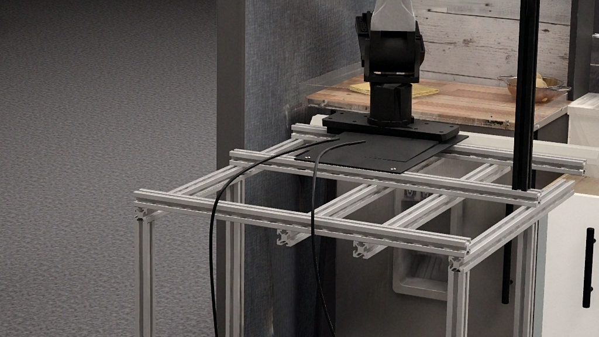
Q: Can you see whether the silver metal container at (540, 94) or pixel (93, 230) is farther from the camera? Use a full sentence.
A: Of the pair the silver metal container at (540, 94) and pixel (93, 230), the one farther out is pixel (93, 230).
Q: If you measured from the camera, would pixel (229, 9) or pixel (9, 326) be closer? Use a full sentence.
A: Pixel (229, 9) and pixel (9, 326) differ in depth, and the closer of them is pixel (229, 9).
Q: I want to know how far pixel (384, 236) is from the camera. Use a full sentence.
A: From the lens, pixel (384, 236) is about 2.10 m away.
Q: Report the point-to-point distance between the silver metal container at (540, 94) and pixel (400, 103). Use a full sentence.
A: The vector from the silver metal container at (540, 94) to pixel (400, 103) has a length of 0.37 m.
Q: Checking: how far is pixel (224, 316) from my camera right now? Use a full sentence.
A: Pixel (224, 316) lies at roughly 2.82 m from the camera.
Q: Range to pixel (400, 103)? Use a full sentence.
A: As far as I can tell, pixel (400, 103) is 2.54 m from the camera.
